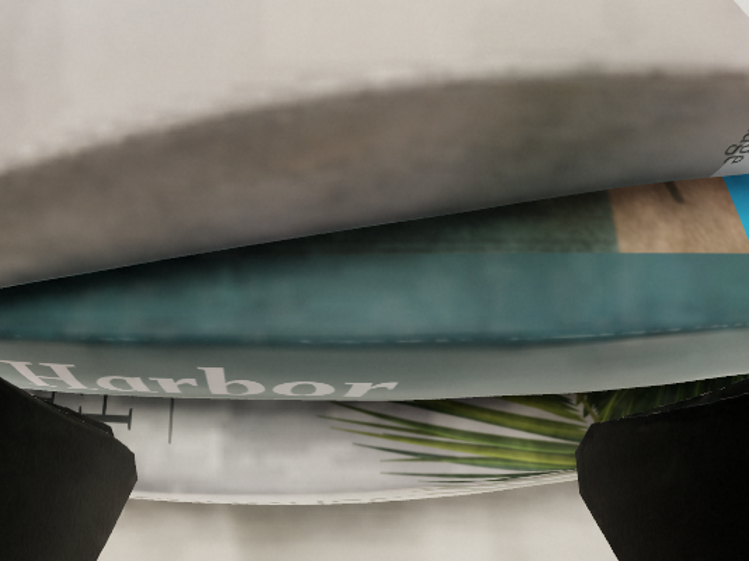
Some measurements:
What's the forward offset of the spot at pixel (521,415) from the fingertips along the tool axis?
For the fingertips to be even with the spot at pixel (521,415), the arm must advance 0.020 meters.
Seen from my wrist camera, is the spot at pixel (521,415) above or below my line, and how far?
In the gripper frame, the vertical correction needed to align with the spot at pixel (521,415) is 0.015 meters down.
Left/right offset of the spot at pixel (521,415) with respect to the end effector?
Relative to the jaws, the side-to-side position of the spot at pixel (521,415) is 0.036 meters to the right.
